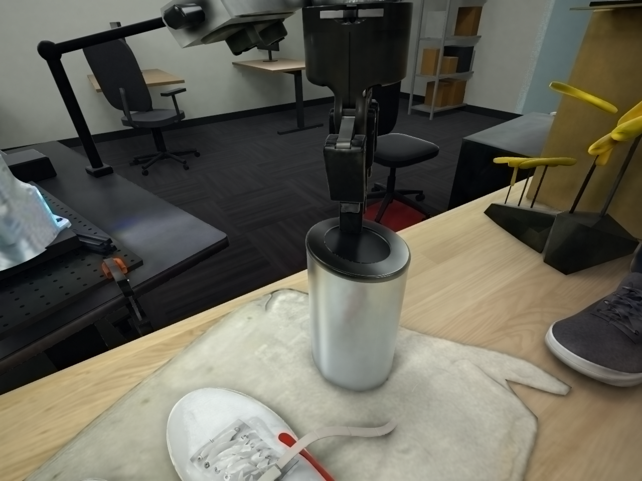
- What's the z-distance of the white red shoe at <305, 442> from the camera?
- Roughly 24.4 centimeters from the viewpoint.
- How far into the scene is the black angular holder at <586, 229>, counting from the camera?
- I'd estimate 48.1 centimeters.
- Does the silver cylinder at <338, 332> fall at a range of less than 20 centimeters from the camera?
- no
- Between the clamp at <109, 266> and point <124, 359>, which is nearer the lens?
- Looks like point <124, 359>.
